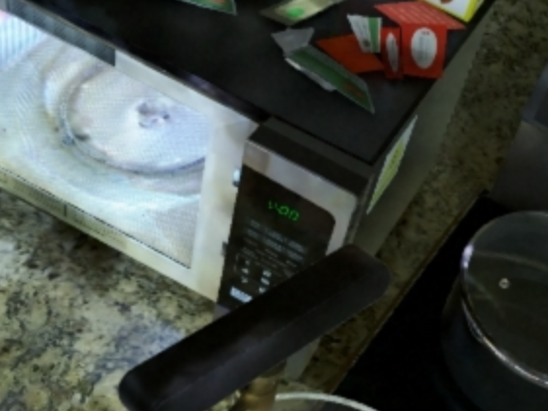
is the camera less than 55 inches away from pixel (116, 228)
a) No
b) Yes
b) Yes
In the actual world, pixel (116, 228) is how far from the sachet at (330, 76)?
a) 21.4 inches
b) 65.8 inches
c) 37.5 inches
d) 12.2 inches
d) 12.2 inches
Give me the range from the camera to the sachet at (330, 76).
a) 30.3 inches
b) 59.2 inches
a) 30.3 inches
